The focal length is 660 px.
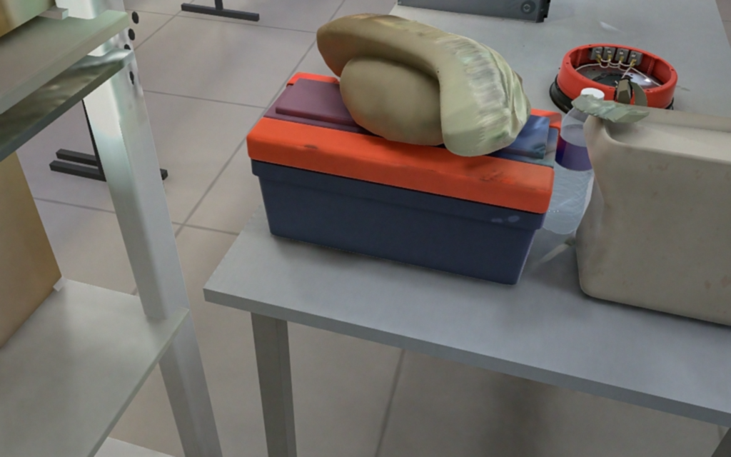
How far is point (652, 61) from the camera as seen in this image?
1336mm

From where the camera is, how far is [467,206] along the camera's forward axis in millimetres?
832

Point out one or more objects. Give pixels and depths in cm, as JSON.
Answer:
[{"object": "crumpled grey-green sheet", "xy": [587, 108], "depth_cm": 77.4}]

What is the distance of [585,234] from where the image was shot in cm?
91.9

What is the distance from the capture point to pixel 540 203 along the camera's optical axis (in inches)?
31.37

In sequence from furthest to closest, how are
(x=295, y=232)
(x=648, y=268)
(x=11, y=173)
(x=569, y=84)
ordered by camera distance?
(x=569, y=84) → (x=295, y=232) → (x=648, y=268) → (x=11, y=173)

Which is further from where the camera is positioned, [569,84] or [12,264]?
[569,84]

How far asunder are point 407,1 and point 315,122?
917 millimetres

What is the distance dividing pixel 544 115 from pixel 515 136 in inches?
5.27

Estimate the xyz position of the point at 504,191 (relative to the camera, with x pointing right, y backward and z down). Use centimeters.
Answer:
(16.7, -80.1, -4.4)

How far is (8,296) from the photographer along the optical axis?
73.9 centimetres

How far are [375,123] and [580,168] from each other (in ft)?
0.993

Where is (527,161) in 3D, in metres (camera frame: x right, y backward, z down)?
(0.204, -0.833, -0.084)

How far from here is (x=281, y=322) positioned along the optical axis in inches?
38.83

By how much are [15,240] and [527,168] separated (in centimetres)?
59.9

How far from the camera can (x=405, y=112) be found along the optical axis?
808mm

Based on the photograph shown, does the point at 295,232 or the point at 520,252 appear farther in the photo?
the point at 295,232

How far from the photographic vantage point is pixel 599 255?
0.853 metres
